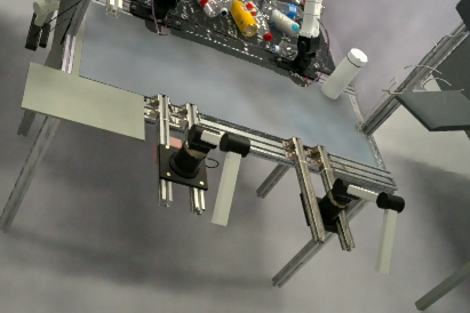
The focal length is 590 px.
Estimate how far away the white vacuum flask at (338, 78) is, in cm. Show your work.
Physical size ≈ 17.9 cm
Edge pixels: (325, 95), (353, 62)
Size in pixels = √((353 - 325)² + (95 - 62)²) = 43 px
Distance = focal length × physical size / size in pixels = 590 × 17.9 / 43 = 245.6 cm
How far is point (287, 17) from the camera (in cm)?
256.9
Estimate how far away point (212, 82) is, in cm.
205.2
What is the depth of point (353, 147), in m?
2.20
